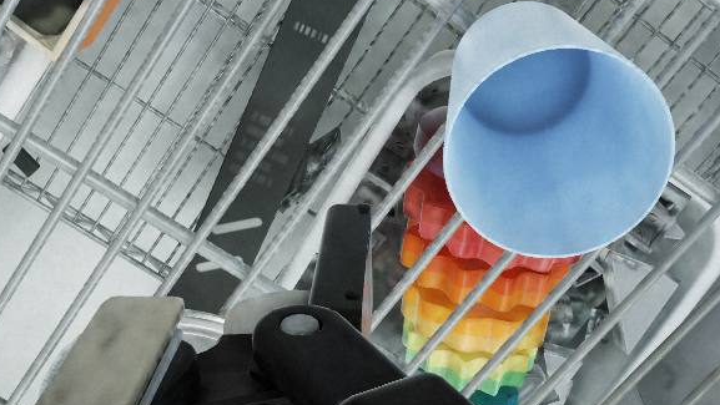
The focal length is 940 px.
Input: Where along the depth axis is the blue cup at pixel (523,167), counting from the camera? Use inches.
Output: The blue cup at pixel (523,167) has a depth from the camera of 10 inches.
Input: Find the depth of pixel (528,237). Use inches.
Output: The distance between the lens and pixel (528,237) is 8 inches.
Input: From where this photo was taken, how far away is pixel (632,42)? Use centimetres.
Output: The camera is separated from pixel (632,42) by 99 centimetres.
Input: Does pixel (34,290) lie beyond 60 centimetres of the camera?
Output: Yes
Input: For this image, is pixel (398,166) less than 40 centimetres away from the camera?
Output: No
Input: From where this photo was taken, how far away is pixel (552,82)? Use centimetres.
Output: Relative to the camera, pixel (552,82) sits at a depth of 26 centimetres.
